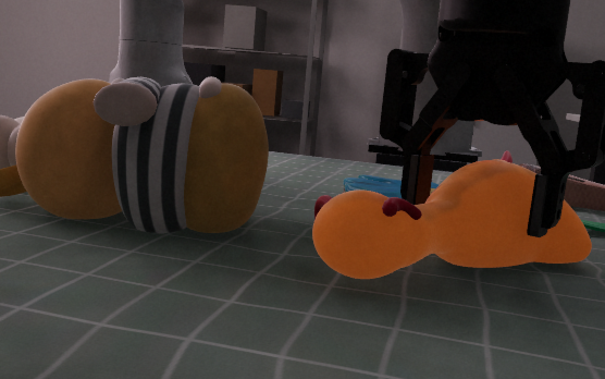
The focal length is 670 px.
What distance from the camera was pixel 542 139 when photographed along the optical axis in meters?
0.392

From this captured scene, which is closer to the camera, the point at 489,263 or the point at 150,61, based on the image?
the point at 489,263

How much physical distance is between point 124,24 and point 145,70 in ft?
0.288

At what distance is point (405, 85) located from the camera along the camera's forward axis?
0.446 meters

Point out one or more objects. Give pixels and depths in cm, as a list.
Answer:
- orange rubber chicken [387,240]: 33.0 cm
- plush toy [208,143]: 40.4 cm

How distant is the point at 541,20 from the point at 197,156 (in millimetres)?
212

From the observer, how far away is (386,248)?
0.330 m

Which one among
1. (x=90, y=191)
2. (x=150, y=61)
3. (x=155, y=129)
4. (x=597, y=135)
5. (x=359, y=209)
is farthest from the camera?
(x=150, y=61)

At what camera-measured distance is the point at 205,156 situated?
0.404 metres

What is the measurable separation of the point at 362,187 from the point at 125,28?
0.734 m

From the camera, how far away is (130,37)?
3.782 feet

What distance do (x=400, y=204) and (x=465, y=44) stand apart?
132mm

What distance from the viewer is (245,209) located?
0.436m

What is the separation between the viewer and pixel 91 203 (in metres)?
0.436

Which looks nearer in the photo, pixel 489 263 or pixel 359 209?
pixel 359 209

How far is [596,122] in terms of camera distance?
1.228ft

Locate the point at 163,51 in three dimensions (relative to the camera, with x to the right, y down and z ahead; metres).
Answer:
(-0.240, -0.238, 1.161)

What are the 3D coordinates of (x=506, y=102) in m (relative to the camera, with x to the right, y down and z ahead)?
(0.122, -0.052, 0.403)
